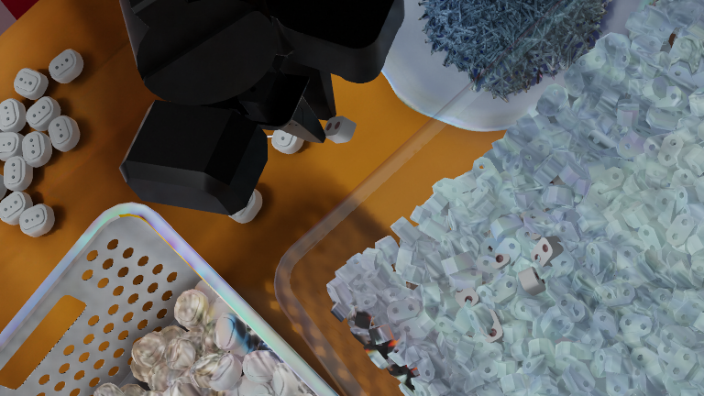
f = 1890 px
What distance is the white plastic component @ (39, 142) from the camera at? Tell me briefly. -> From where the picture was taken, the white plastic component @ (39, 142) is about 122.1 centimeters away.
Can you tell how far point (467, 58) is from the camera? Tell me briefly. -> From the viewpoint of this photo, point (467, 58) is 111.1 centimeters away.
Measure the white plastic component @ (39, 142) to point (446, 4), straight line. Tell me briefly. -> The white plastic component @ (39, 142) and point (446, 4) are 28.9 centimeters apart.
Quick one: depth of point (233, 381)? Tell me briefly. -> The distance from the camera to point (233, 381) is 110.0 centimeters.
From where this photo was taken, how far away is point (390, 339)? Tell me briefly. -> Point (390, 339) is at a depth of 98.0 centimeters.
